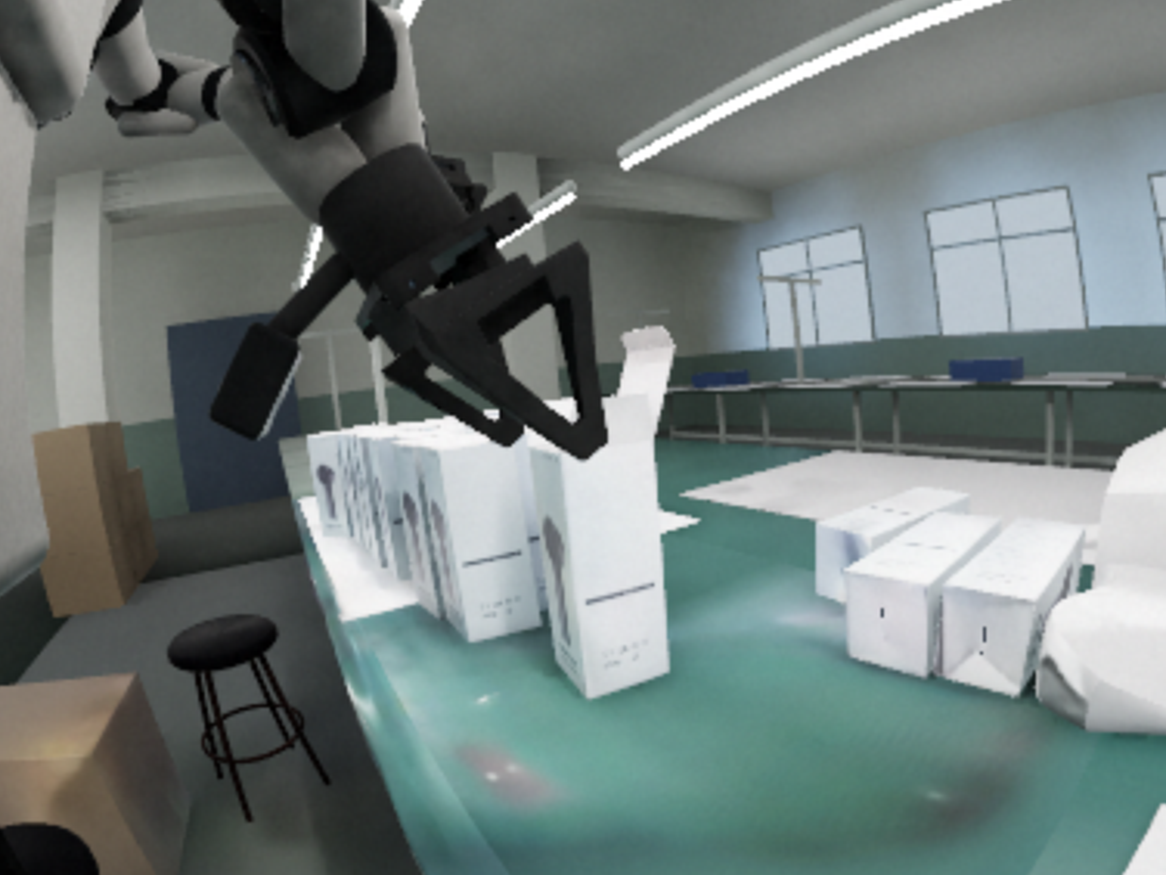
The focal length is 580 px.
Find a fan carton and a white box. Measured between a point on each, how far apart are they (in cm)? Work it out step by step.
Fan carton: at (333, 482), depth ≈ 91.3 cm
White box: at (603, 603), depth ≈ 38.7 cm
Gap across the image ≈ 44.1 cm
Depth gap = 91.3 - 38.7 = 52.6 cm
Straight-line distance = √(gap across the image² + depth gap²) = √(44.1² + 52.6²) = 68.6 cm
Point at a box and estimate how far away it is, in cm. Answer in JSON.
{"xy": [900, 612], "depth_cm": 35.3}
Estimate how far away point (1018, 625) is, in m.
0.284
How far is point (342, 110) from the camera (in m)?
0.186
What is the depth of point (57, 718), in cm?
78.1
